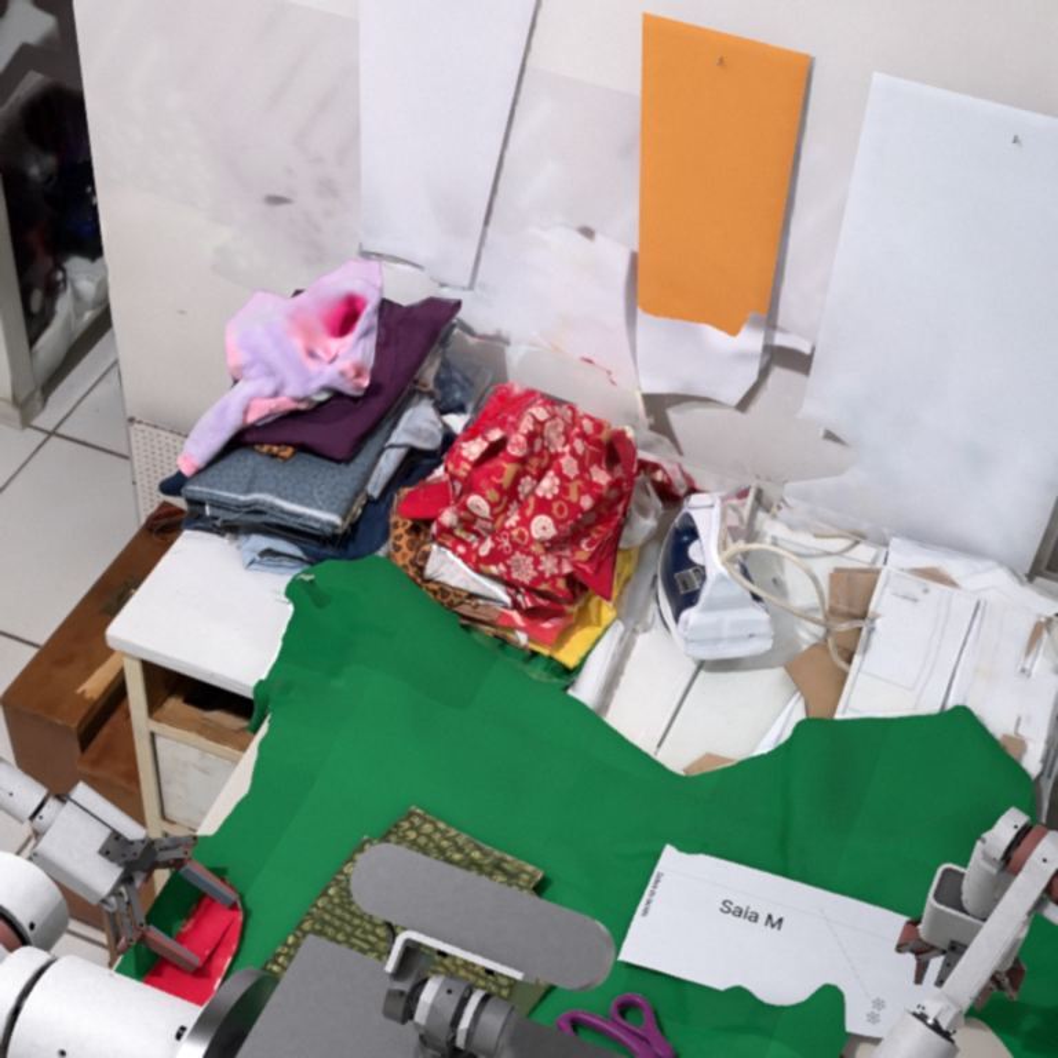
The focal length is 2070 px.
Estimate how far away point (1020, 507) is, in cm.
243.4
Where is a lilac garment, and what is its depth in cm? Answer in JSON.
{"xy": [336, 310], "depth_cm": 234.1}
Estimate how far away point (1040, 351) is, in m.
2.295
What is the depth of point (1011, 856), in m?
1.663
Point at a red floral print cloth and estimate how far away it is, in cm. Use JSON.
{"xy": [517, 525], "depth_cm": 224.6}
